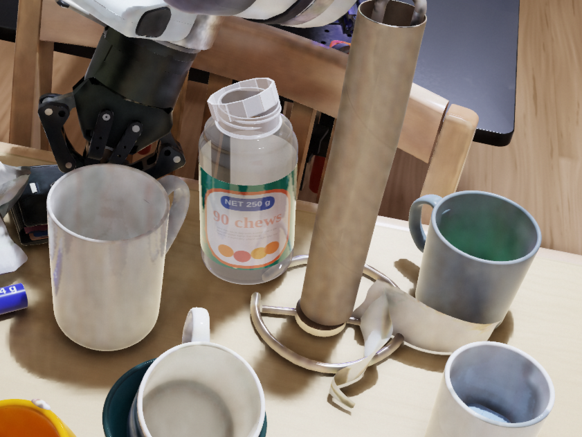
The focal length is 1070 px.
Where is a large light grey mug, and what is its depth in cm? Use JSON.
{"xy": [112, 276], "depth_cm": 77.2}
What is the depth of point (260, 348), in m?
0.855
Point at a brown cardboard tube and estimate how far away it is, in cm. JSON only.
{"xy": [343, 257], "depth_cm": 81.2}
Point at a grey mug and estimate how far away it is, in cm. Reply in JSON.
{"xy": [473, 244], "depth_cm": 91.9}
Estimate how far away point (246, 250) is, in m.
0.865
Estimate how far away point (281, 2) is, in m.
0.702
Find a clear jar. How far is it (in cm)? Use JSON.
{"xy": [250, 130], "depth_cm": 81.3}
